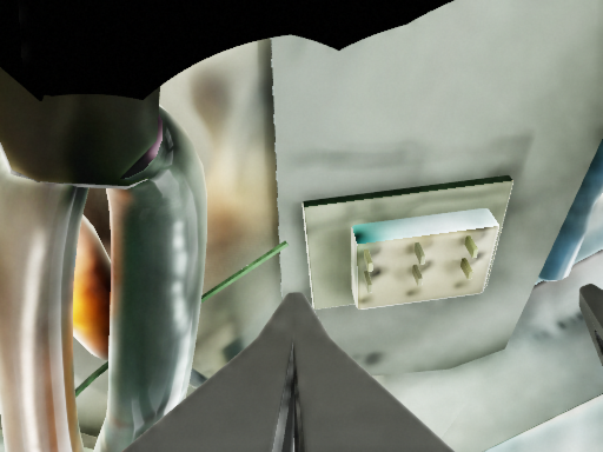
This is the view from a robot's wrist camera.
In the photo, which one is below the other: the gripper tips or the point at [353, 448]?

The point at [353, 448].

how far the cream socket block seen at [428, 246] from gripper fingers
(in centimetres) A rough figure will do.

Approx. 5 cm.

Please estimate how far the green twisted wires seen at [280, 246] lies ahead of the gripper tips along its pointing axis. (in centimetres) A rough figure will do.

Approx. 3 cm.

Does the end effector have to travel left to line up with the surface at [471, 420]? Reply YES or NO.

NO.

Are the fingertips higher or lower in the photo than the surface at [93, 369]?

Higher.

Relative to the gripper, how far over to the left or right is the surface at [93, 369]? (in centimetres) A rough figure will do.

8 cm to the left.

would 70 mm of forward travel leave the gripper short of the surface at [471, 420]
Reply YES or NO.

NO.

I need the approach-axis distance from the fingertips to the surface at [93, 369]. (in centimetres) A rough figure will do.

Approx. 4 cm.

